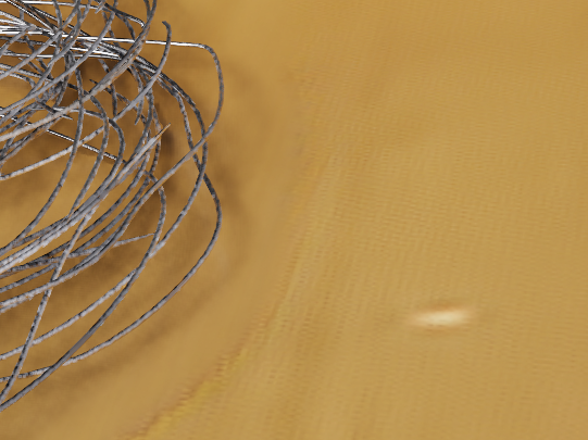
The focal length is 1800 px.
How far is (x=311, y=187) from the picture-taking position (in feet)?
0.77

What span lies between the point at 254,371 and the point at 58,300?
28 millimetres

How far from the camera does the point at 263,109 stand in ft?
0.83

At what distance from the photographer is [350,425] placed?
0.19 meters

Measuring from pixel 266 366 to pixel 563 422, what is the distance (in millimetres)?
33

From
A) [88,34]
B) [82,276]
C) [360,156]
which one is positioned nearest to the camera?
[82,276]

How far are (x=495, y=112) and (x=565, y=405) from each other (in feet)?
0.21

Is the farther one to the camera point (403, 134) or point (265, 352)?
point (403, 134)

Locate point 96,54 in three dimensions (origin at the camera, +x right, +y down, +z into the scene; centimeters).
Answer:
(-2.8, -2.4, 25.6)

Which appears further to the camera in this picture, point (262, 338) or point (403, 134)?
point (403, 134)

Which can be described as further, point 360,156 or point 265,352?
point 360,156

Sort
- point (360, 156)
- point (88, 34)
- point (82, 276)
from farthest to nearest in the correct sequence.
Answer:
point (88, 34)
point (360, 156)
point (82, 276)

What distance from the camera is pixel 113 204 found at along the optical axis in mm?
225

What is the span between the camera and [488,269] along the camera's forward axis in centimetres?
21.6

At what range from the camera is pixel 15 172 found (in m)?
0.23

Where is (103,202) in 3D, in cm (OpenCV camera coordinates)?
(-2.5, -0.2, 23.3)

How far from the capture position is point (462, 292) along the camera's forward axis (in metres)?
0.21

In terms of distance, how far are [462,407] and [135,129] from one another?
0.248ft

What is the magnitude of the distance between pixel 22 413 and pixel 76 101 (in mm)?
57

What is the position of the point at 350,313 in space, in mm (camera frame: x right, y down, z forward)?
(7, 11, 210)

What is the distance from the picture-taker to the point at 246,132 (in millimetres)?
247

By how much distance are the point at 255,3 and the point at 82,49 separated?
34mm

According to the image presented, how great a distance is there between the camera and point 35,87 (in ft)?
0.80
